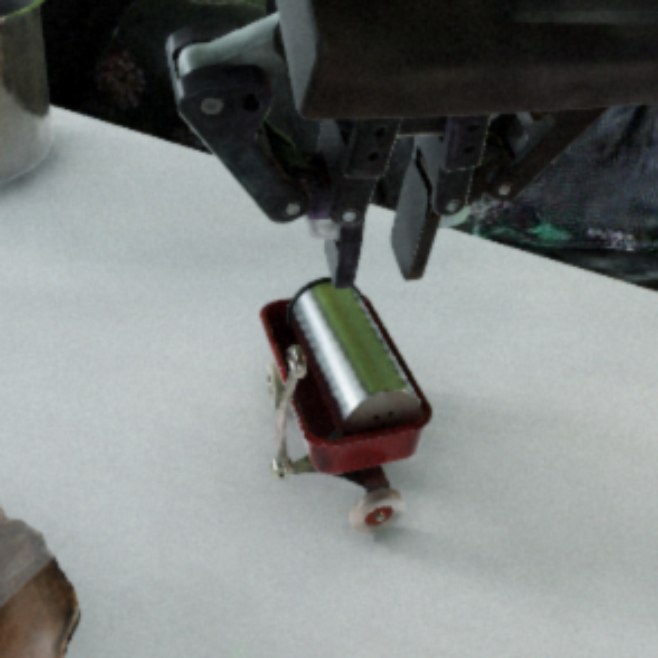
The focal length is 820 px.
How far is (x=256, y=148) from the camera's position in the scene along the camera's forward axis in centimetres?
22.9

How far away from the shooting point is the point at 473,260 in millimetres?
495

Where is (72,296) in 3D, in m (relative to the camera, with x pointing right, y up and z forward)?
(-0.130, 0.019, 0.459)

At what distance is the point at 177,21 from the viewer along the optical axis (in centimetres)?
105.9

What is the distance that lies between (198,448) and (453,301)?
0.550 feet

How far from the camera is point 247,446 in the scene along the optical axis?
14.39 inches

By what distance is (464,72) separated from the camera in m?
0.108

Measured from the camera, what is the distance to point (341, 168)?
0.802 feet

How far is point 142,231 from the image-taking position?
0.517m

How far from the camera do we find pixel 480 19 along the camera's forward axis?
0.105 meters

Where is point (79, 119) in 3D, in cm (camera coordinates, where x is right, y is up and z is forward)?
(-18.4, 16.1, 65.8)

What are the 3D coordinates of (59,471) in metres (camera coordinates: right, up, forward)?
(-0.104, -0.055, 0.356)

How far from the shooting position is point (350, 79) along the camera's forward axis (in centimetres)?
10.5
